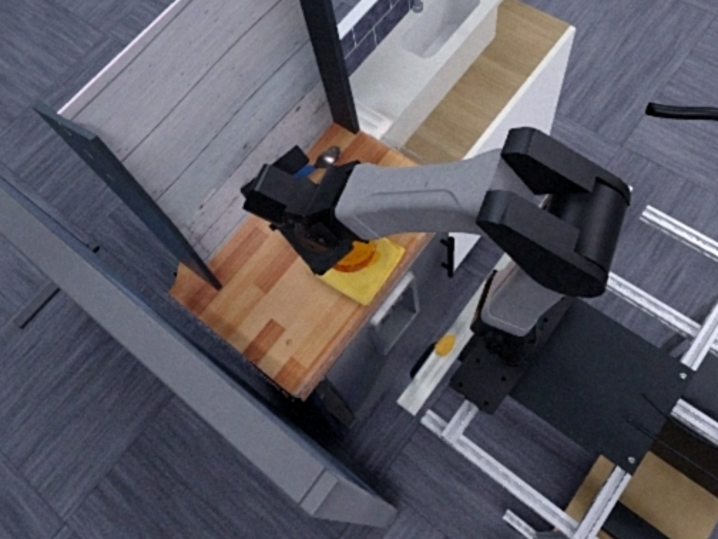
Quick one: depth of point (426,442)? (in metres) Leave out the unit. 1.46
Give the depth of point (517,469) relative to the camera. (in metres) Leave out the unit. 1.42
Taking 0.7 meters as the threshold, is point (426,405) beyond it from the camera? Yes
From this vantage point, how far off is point (667,2)? (in metres) Leave out the unit. 1.81
So which is further, point (486,354) or point (198,381)? point (486,354)
What distance is point (549,335) from the camera at? (in metres) Leave out the unit. 0.89
